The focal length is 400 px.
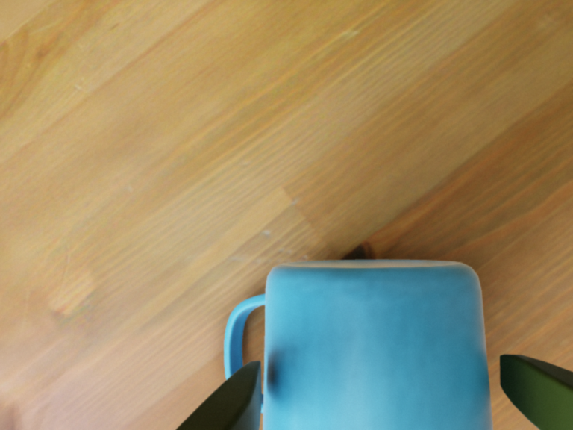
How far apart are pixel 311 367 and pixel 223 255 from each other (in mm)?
89

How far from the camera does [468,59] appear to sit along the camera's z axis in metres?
0.196

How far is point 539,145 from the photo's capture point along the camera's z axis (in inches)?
7.73

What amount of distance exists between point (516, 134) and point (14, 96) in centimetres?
25.0

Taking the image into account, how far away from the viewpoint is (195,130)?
197mm

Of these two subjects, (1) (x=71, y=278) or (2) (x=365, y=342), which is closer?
(2) (x=365, y=342)

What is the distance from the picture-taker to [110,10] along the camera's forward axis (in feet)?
0.645

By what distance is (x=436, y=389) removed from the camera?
0.115 m

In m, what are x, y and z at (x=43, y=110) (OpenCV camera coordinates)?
(-0.121, -0.052, 0.197)

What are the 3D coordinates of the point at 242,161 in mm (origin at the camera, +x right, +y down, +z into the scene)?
(-22, -27, 197)

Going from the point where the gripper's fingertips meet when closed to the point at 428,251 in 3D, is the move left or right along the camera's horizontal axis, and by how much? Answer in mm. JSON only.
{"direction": "right", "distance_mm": 37}

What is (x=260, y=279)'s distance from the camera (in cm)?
19.7

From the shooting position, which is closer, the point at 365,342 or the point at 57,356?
the point at 365,342

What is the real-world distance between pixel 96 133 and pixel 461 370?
0.188 metres

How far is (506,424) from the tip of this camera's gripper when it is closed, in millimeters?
105

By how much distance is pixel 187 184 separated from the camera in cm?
19.7

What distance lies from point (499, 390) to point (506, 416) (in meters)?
0.013

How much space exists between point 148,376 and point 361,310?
132mm

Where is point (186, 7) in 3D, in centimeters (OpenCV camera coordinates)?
(-5.0, -10.3, 19.7)

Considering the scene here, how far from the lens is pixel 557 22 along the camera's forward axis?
7.73 inches

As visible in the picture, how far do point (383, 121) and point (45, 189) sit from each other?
0.171m

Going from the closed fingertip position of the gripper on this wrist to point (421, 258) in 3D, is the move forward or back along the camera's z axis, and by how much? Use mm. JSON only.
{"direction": "forward", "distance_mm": 55}

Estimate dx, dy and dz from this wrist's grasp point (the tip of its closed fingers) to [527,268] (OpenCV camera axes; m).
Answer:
(0.086, -0.030, 0.055)

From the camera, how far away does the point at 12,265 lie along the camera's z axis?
19.7cm
